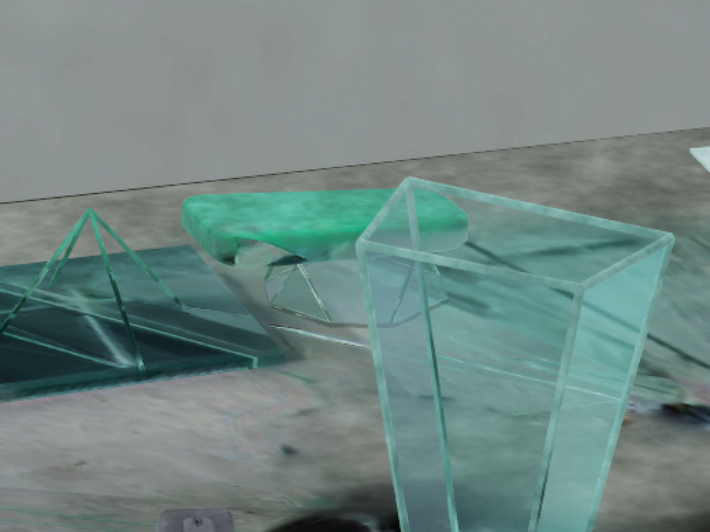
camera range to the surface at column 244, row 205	2.43 meters
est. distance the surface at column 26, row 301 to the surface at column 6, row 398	0.18 meters
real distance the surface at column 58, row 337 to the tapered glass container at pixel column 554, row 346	0.82 meters
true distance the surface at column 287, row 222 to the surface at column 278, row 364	0.12 meters
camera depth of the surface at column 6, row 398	2.38 meters
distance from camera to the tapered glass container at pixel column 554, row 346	1.73 meters
